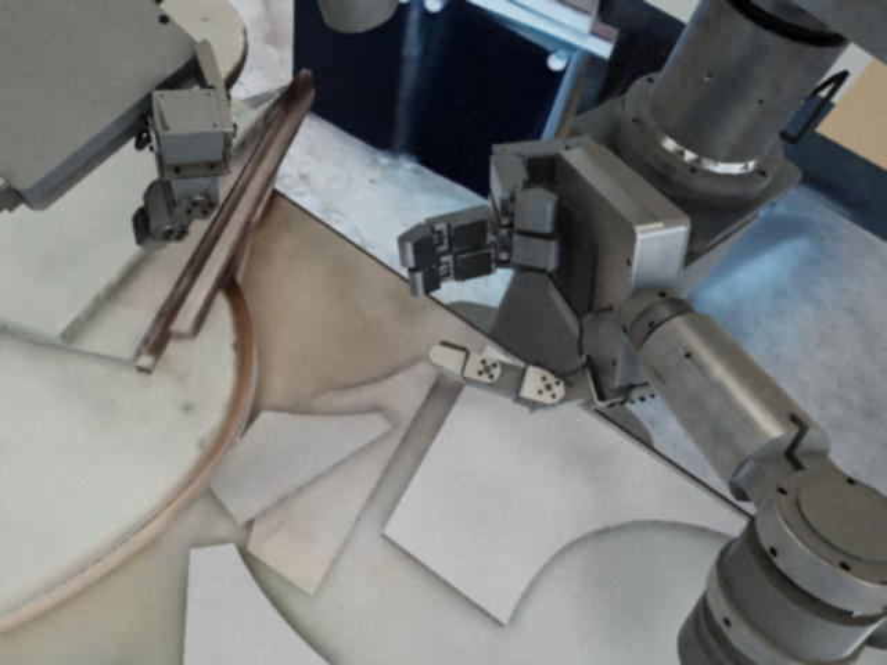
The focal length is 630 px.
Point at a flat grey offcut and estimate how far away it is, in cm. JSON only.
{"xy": [257, 477], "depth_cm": 49.5}
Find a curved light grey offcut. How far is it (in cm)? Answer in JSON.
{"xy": [495, 517], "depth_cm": 51.0}
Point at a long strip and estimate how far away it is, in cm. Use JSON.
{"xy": [250, 198], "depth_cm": 58.3}
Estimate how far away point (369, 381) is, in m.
0.57
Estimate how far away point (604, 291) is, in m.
0.40
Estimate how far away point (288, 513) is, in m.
0.49
